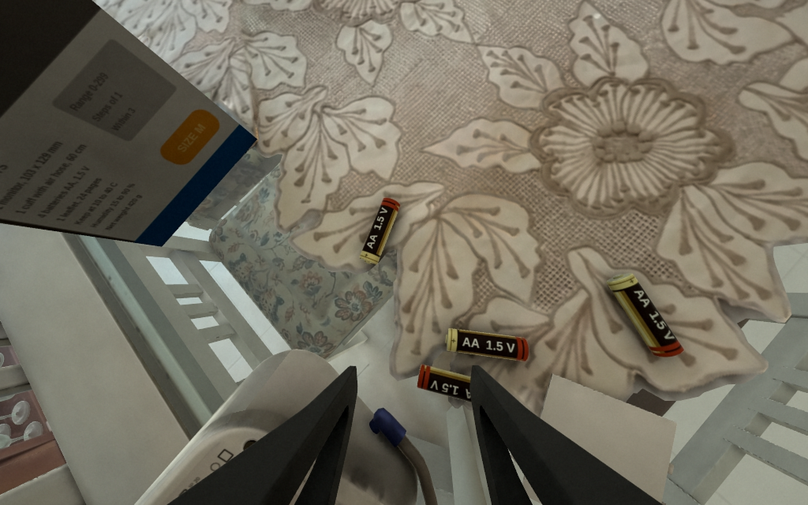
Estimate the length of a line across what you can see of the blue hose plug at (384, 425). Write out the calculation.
Physical size ~ 2.1 cm
Opposite edges: (374, 415), (400, 441)
Size in pixels = sqrt((400 - 374)**2 + (441 - 415)**2) = 37 px
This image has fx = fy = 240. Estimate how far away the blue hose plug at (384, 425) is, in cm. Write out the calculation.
Distance = focal length * physical size / size in pixels = 240 * 2.1 / 37 = 13.6 cm
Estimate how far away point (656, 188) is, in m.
0.165
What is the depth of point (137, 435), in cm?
18.5
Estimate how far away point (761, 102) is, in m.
0.167
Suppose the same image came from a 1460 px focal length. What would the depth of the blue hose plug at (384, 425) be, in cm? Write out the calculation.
Distance = focal length * physical size / size in pixels = 1460 * 2.1 / 37 = 82.9 cm
